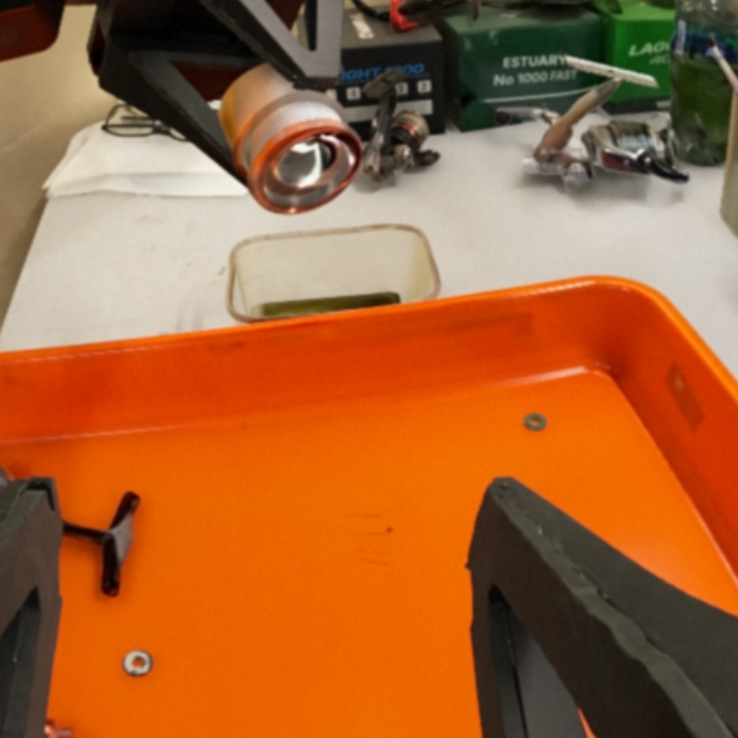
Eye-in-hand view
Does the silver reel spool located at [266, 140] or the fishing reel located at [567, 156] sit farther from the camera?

The fishing reel.

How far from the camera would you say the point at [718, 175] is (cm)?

56 cm.

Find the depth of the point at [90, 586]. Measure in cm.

30 cm.

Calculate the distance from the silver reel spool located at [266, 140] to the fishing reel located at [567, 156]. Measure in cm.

40 cm.

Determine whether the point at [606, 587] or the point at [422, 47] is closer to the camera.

The point at [606, 587].

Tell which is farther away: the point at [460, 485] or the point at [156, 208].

The point at [156, 208].

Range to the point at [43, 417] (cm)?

36 cm.

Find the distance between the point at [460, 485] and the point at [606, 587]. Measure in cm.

27 cm.

